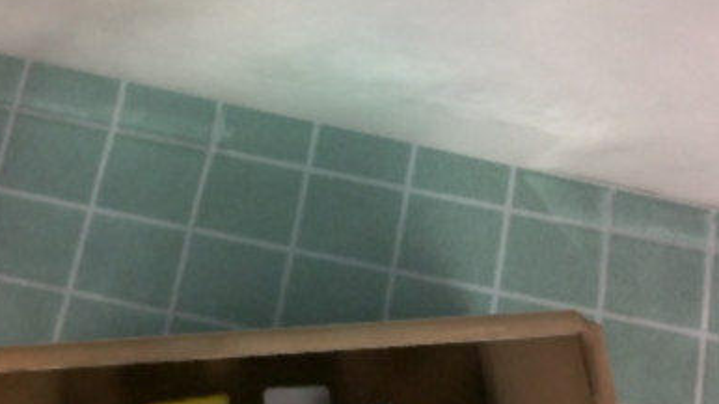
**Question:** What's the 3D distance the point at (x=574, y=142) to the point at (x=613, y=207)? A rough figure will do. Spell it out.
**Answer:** six centimetres

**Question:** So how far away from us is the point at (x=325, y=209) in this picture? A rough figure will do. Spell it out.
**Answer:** thirty-seven centimetres

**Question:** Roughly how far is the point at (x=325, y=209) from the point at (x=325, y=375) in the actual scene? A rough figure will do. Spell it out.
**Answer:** seven centimetres

